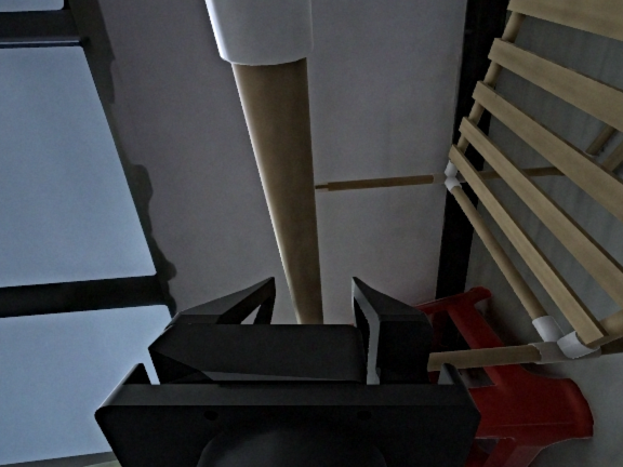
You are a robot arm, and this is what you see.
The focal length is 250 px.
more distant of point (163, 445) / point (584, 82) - point (584, 82)
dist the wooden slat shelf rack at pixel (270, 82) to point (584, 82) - 32.3 cm
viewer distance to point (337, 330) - 8.7 cm
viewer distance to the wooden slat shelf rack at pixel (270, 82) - 5.7 cm
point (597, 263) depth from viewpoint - 21.2 cm
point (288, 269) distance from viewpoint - 11.6 cm
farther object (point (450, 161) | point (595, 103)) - point (450, 161)
